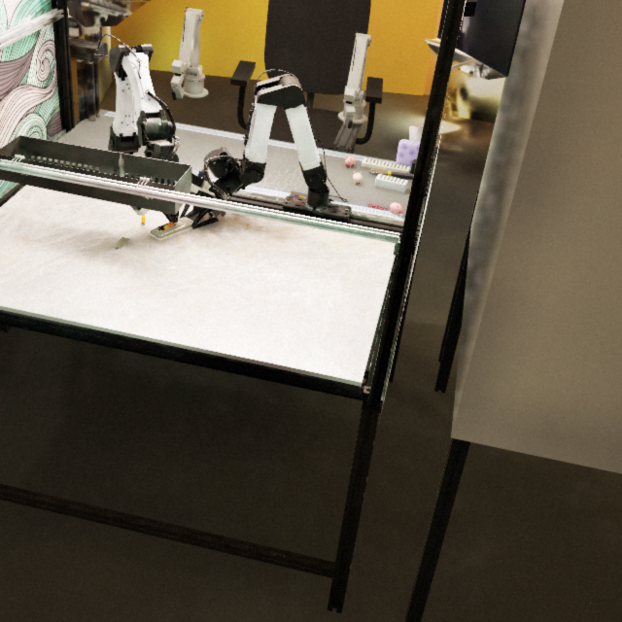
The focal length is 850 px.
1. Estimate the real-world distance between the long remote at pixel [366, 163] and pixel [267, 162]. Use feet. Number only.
1.1
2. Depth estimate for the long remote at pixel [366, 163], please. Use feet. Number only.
9.2
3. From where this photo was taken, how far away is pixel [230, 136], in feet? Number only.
9.6
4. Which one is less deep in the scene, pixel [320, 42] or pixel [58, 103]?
pixel [58, 103]
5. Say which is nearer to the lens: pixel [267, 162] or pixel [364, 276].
pixel [364, 276]
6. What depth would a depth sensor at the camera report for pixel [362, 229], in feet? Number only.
5.4
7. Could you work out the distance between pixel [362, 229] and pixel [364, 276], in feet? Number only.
2.0
